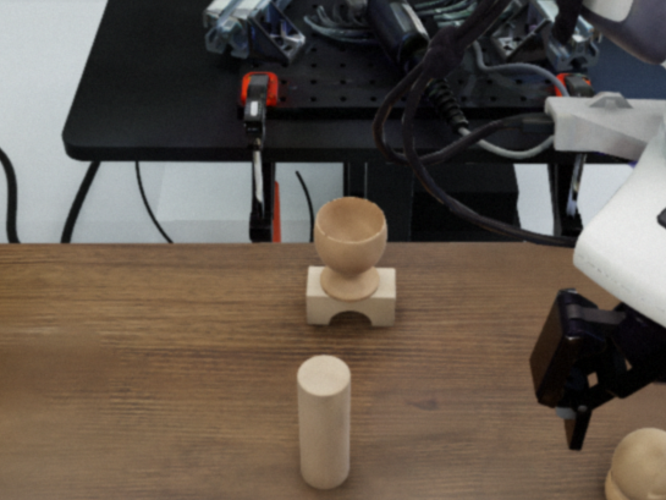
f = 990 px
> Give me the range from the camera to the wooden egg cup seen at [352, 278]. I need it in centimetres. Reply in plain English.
About 67.0cm.
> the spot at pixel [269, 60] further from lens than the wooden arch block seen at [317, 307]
yes
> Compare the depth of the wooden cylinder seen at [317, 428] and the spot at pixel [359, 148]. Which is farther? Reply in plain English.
The spot at pixel [359, 148], I'd say.
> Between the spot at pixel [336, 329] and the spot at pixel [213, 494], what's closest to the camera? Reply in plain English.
The spot at pixel [213, 494] is closer to the camera.
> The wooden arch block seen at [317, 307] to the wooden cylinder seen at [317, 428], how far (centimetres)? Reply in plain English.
Roughly 14.1cm.
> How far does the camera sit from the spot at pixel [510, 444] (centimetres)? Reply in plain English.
61.9cm.
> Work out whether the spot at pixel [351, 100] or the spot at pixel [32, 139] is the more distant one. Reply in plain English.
My answer is the spot at pixel [32, 139].
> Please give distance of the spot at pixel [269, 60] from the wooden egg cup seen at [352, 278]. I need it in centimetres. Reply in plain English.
Straight line: 28.5cm.
